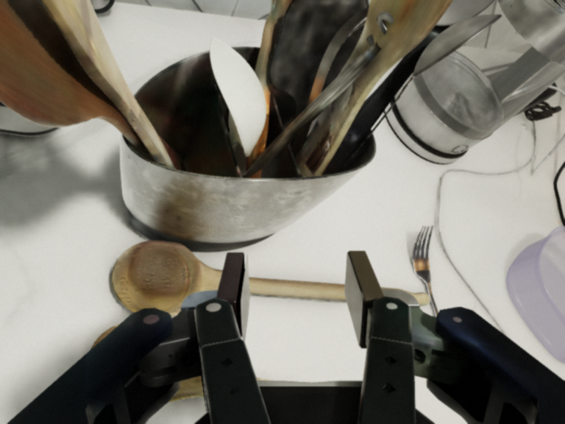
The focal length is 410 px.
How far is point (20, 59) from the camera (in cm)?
14.2
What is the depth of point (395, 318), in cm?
12.3
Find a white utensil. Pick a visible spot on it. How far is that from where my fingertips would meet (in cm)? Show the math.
Where the fingertips would meet: pixel (297, 271), depth ≈ 17.7 cm
White utensil: pixel (237, 79), depth ≈ 25.1 cm
Forward = object depth - fingertip depth = 25.1 - 17.7 = 7.4 cm
Right of the fingertips ≈ -3.4 cm
Down from the fingertips ≈ -10.5 cm
Straight-line distance = √(forward² + right² + down²) = √(7.4² + (-3.4)² + (-10.5)²) = 13.3 cm
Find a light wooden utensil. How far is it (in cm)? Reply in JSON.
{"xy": [97, 55], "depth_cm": 18.0}
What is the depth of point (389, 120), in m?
0.596
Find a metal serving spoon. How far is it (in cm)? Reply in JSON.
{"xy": [467, 26], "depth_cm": 27.2}
